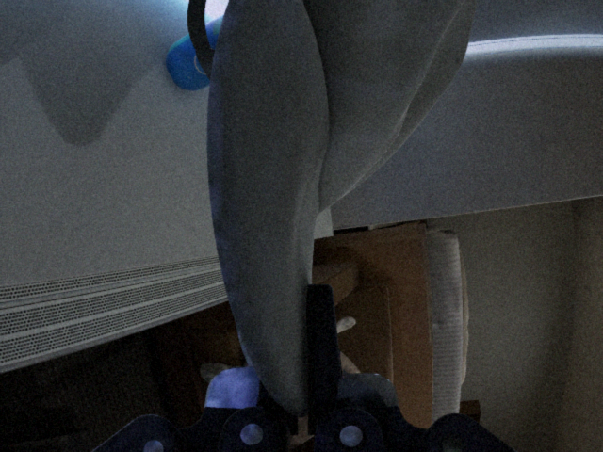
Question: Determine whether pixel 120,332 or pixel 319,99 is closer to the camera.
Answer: pixel 319,99

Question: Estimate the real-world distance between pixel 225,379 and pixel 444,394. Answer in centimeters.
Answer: 164 centimeters

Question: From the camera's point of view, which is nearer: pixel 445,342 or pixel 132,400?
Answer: pixel 132,400

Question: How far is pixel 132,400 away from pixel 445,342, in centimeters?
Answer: 139 centimeters

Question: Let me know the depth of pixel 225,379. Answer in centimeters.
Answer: 6 centimeters

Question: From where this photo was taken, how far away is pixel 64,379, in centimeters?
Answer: 69 centimeters

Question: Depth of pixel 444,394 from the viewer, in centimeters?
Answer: 128 centimeters

